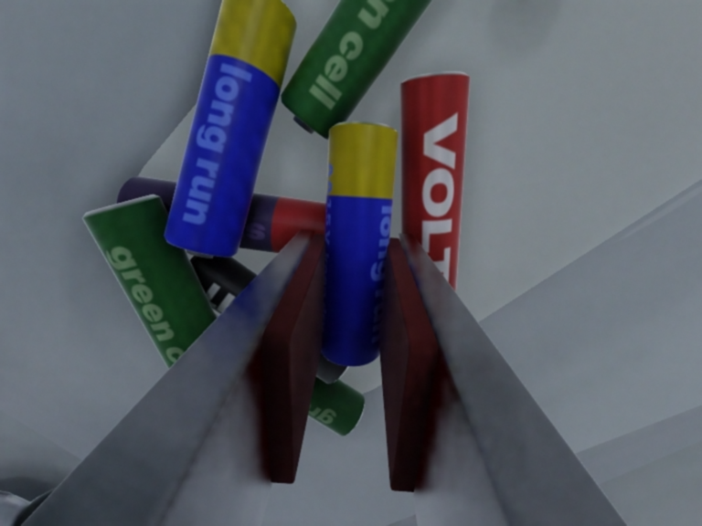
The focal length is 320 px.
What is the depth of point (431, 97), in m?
0.061
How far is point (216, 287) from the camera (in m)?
0.078
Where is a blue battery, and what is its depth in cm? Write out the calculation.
Location: (369, 173)
Opposite edges: (344, 366), (364, 121)
Apparent size = √((364 - 344)² + (366 - 121)²) = 246 px
True size ≈ 4.8 cm
Distance = focal length · true size / apparent size = 320 · 4.8 / 246 = 6.2 cm
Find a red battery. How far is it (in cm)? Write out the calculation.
Location: (435, 217)
Opposite edges: (400, 181), (463, 181)
Apparent size = 463 - 400 = 63 px
True size ≈ 1.3 cm
Distance = focal length · true size / apparent size = 320 · 1.3 / 63 = 6.6 cm
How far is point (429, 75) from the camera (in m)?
0.060
